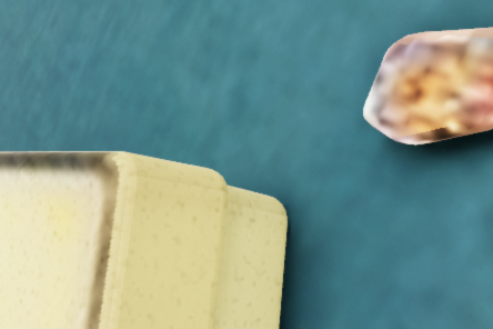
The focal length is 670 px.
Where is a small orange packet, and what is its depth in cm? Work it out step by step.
Pixel: (436, 106)
Edges: (439, 31), (460, 136)
Span in pixels = √((460 - 439)² + (136 - 31)²) = 107 px
True span ≈ 2.8 cm
Depth = focal length · true span / span in pixels = 670 · 2.8 / 107 = 17.5 cm
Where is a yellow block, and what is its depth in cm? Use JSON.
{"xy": [140, 268], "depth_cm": 16.7}
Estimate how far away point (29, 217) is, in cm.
19.1
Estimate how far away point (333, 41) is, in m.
0.212
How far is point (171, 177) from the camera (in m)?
0.173
